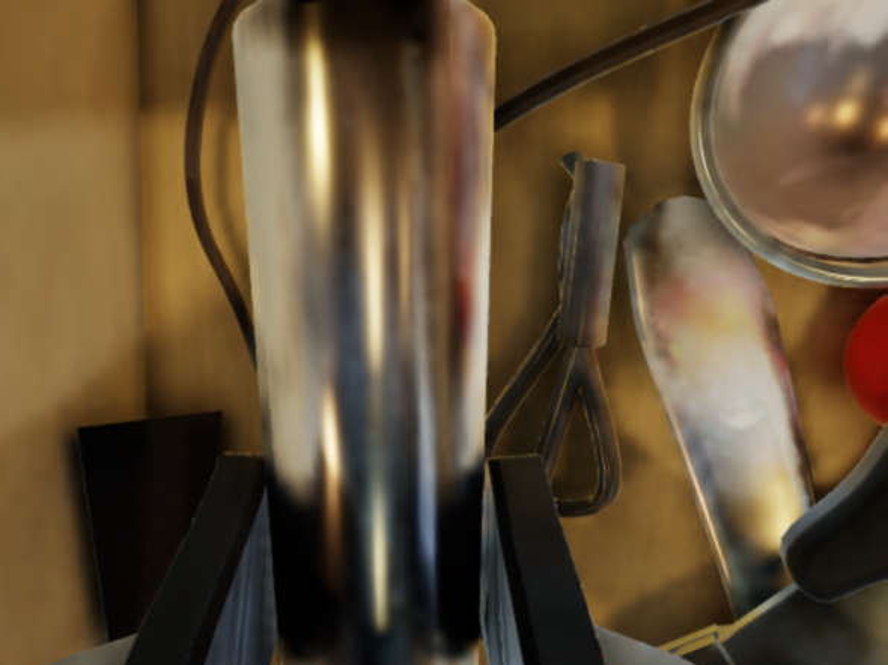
The gap from the gripper tips to the small dark utensil seen at (569, 330) is around 3.9 centimeters.
Along its own axes, the gripper should go toward the dark cord seen at (699, 20) by 3.6 centimeters right and 5.8 centimeters up.
The approach depth from the fingertips to the dark cord seen at (699, 20) is about 1.7 centimeters.
